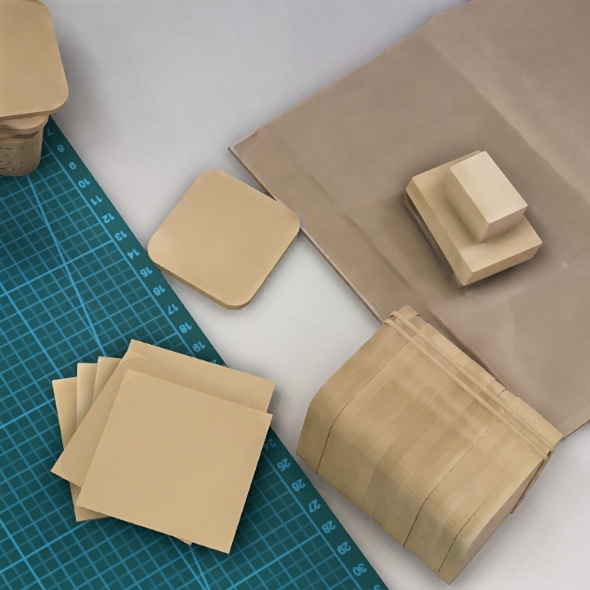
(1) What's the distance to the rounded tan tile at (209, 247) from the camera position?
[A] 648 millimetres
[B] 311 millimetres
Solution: [A]
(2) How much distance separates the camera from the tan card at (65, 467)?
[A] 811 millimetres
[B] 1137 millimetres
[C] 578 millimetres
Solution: [C]
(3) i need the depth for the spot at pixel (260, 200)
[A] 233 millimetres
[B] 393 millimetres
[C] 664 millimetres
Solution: [C]
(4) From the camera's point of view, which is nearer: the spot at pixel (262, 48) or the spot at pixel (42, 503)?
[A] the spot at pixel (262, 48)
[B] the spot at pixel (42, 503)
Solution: [B]
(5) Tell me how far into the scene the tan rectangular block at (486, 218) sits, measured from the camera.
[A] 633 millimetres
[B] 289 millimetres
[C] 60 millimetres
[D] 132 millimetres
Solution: [A]
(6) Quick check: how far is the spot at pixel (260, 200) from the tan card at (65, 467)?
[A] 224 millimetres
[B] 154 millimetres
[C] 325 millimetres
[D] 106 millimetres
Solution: [B]
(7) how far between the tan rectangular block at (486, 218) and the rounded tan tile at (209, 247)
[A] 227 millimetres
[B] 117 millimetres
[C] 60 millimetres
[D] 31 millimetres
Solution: [B]
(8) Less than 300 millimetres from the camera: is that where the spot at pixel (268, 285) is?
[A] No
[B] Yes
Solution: [A]
